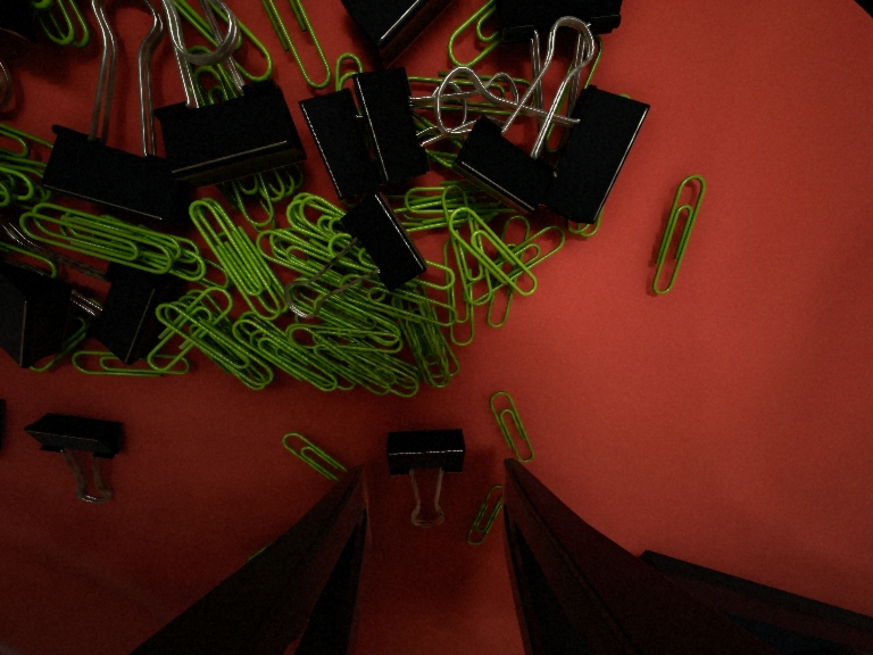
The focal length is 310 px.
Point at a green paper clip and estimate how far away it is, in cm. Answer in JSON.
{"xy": [300, 375], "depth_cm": 8.8}
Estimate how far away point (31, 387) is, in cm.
9.2
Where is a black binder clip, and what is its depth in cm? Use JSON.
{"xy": [401, 447], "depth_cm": 9.8}
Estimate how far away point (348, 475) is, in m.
0.088
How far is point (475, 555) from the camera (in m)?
0.130
